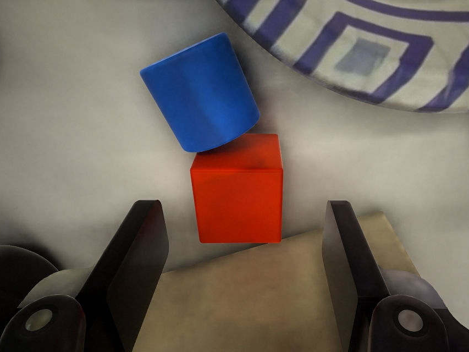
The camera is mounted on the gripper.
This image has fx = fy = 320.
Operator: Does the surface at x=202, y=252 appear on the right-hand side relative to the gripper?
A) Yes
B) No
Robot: B)
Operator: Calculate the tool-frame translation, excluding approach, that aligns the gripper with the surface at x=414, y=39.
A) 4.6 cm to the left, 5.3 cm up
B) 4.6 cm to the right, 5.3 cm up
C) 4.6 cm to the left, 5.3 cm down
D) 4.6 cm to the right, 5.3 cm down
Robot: B)
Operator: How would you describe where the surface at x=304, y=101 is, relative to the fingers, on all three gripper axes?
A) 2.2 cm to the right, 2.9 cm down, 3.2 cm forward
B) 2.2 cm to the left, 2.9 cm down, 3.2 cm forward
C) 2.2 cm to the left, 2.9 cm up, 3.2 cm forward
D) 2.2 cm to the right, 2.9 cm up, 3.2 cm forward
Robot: D)
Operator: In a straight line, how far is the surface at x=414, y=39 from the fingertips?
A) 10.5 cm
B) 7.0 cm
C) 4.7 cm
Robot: B)
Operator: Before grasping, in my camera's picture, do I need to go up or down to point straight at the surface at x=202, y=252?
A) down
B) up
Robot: A)
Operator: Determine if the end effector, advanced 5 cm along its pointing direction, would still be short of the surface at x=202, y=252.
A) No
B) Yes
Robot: A)
